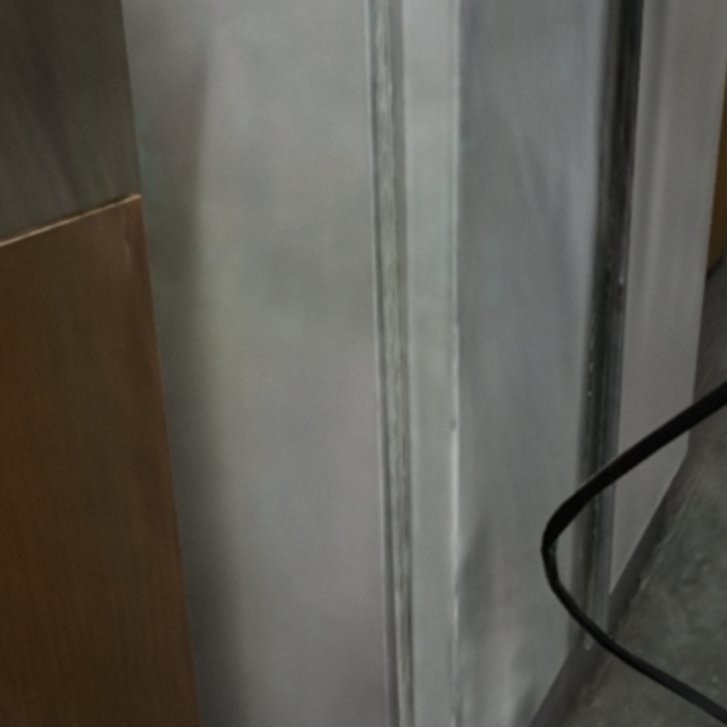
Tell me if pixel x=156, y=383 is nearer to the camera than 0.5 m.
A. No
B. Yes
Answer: A
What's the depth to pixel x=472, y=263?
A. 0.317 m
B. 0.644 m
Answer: B
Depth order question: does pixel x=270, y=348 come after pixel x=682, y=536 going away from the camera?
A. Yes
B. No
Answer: B
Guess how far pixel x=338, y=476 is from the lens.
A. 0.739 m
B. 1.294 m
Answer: A
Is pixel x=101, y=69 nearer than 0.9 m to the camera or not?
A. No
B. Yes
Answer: B
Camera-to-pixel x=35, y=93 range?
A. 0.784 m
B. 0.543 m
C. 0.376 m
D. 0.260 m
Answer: B
